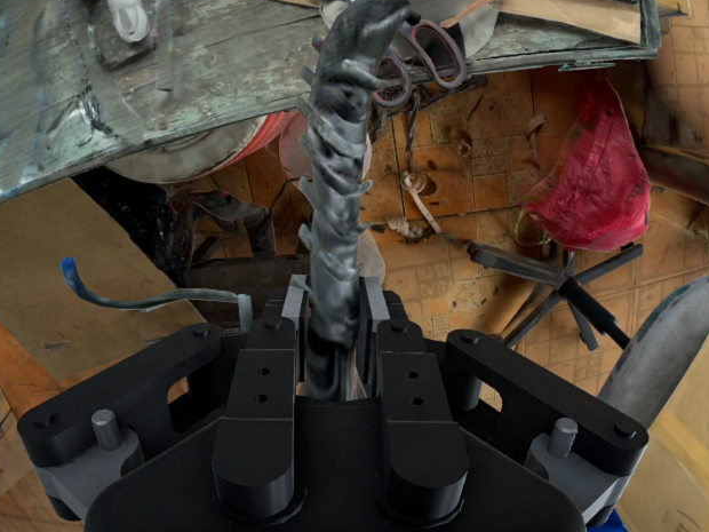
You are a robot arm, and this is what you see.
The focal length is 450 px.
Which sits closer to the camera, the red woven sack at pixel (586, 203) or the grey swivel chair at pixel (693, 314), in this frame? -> the grey swivel chair
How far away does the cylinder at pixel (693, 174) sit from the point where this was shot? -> 82.2 cm
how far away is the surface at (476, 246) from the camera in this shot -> 111.2 cm
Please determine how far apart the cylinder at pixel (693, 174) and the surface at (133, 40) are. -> 109.7 cm
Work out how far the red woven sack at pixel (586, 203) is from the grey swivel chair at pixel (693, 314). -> 46.8 cm
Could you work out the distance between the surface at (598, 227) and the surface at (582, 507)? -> 102.7 cm
